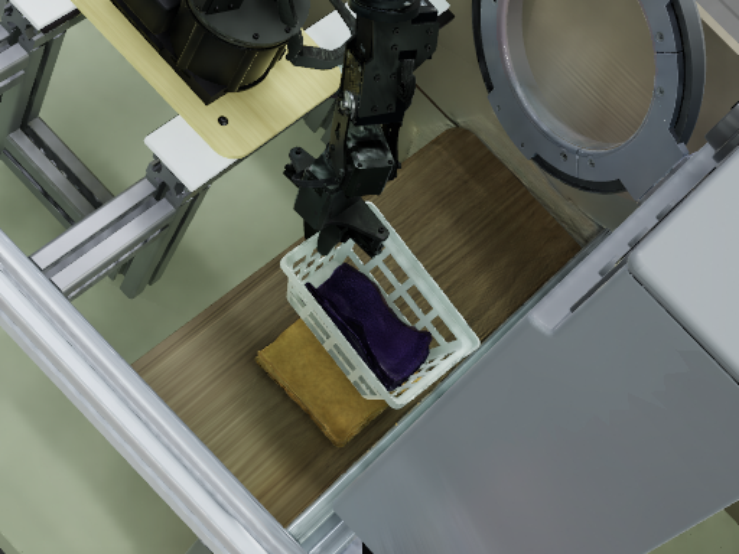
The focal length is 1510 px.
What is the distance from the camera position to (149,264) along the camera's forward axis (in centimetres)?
127.9

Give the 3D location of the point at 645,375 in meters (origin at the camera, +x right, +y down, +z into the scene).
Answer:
(0.149, 0.053, 0.812)

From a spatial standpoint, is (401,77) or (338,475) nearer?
(401,77)

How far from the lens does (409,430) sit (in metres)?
1.00

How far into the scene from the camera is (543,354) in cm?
86.0

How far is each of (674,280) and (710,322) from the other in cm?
2.8

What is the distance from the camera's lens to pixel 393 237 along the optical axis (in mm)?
1188

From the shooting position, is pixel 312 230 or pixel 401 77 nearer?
pixel 401 77

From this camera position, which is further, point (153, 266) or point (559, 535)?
point (153, 266)

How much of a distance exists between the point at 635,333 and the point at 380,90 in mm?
297

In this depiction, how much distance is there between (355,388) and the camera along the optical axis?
1216 millimetres

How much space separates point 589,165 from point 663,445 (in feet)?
1.40

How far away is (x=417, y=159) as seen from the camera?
1.36 metres

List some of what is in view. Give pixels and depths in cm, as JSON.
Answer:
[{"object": "white basket", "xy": [465, 346], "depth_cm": 118.1}]

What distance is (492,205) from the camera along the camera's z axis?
4.474 ft

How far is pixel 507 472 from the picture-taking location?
3.113 ft

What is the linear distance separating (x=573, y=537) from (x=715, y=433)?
0.556 feet

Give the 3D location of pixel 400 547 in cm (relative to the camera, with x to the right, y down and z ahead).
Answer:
(2.2, 19.6, 109.0)
